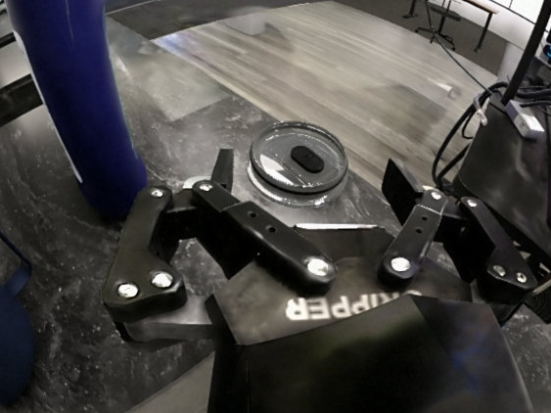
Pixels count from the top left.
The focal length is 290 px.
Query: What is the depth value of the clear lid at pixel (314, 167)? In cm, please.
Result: The depth is 22.8 centimetres.
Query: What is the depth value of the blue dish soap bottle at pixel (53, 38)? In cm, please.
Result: The depth is 10.2 centimetres.
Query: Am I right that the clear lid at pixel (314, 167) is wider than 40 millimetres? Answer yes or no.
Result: yes
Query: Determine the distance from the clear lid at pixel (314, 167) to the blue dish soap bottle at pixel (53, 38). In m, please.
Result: 0.195 metres or so.
